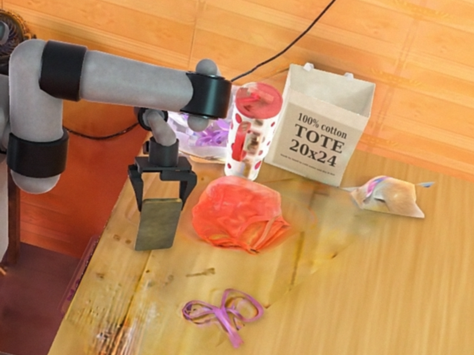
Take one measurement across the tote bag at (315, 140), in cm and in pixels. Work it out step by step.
True size ~ 24.6 cm
Opposite edges: (305, 177), (334, 74)
Apparent size = sqrt((334 - 305)**2 + (177 - 74)**2) = 107 px
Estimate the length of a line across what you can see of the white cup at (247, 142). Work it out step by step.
True size ~ 9.3 cm
Opposite edges: (227, 139), (269, 147)
Apparent size = sqrt((269 - 227)**2 + (147 - 139)**2) = 43 px
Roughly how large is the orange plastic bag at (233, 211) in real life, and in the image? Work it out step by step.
True size ~ 18.5 cm
Opposite edges: (199, 200), (280, 227)
Apparent size = sqrt((280 - 199)**2 + (227 - 200)**2) = 85 px
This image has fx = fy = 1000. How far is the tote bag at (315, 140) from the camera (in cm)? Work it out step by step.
Depth = focal length * true size / apparent size = 1000 * 24.6 / 107 = 229.9 cm
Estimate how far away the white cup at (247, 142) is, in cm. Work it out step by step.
Depth = focal length * true size / apparent size = 1000 * 9.3 / 43 = 216.3 cm
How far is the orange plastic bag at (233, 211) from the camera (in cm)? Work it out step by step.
Depth = focal length * true size / apparent size = 1000 * 18.5 / 85 = 217.6 cm
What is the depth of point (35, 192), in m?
1.631
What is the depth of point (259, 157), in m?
2.185
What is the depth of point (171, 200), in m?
1.946
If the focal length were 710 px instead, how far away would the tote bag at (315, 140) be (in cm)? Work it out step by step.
Depth = focal length * true size / apparent size = 710 * 24.6 / 107 = 163.2 cm
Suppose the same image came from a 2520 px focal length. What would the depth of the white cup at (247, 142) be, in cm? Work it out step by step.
Depth = focal length * true size / apparent size = 2520 * 9.3 / 43 = 545.0 cm
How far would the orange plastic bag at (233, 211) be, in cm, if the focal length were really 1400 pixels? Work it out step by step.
Depth = focal length * true size / apparent size = 1400 * 18.5 / 85 = 304.7 cm
